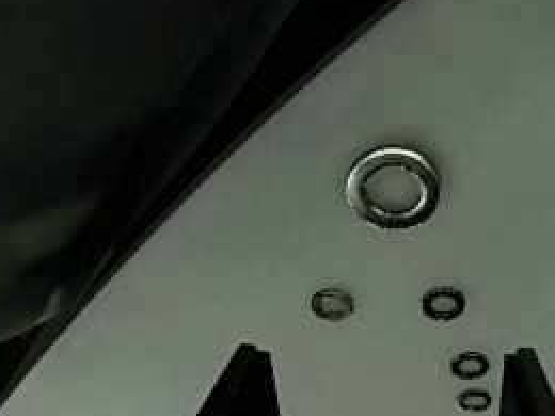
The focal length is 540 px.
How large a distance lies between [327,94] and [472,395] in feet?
0.563

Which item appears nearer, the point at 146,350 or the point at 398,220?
the point at 398,220

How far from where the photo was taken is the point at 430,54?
171mm

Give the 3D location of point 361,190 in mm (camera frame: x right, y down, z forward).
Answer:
(31, -6, 202)

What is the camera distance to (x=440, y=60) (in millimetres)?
171

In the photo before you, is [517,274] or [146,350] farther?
[146,350]

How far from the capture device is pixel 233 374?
0.107 meters

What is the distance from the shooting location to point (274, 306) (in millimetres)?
249

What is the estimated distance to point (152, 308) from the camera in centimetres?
26.9

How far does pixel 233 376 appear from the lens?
4.17 inches

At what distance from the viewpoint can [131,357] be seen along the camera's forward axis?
0.976 feet

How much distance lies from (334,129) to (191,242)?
8.5cm

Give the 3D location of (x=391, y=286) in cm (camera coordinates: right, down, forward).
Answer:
(4.8, 3.4, 22.8)

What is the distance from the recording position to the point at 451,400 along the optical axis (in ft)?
0.862

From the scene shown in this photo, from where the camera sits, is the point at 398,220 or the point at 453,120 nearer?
the point at 453,120

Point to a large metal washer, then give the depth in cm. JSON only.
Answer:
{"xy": [432, 199], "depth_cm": 19.7}

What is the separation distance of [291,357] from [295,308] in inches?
1.37

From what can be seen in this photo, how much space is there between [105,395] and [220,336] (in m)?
0.117
